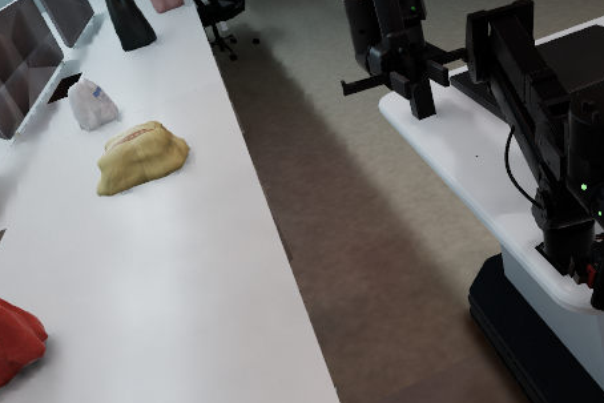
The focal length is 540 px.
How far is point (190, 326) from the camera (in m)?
0.755
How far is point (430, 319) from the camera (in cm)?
163.5
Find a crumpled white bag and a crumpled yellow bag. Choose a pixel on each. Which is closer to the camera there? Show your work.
Crumpled white bag: at (87, 105), depth ≈ 159.0 cm
Crumpled yellow bag: at (156, 157), depth ≈ 119.3 cm
Comparison: 119.3 < 159.0
Closer to the camera: crumpled yellow bag
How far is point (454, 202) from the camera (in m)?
2.104
